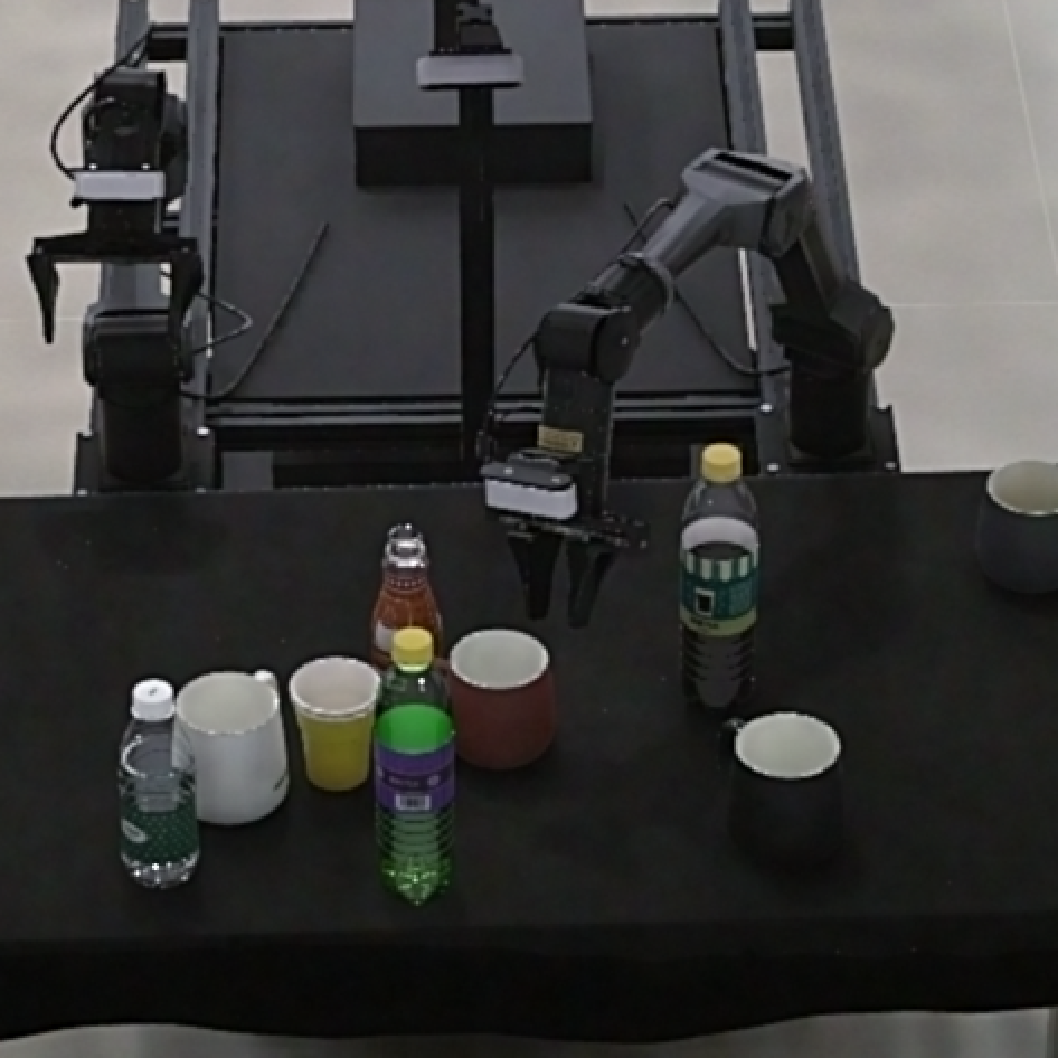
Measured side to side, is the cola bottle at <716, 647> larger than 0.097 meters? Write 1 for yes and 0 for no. 0
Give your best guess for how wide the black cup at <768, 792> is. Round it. Around 0.1 meters.
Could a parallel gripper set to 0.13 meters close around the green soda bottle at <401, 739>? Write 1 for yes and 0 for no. 1
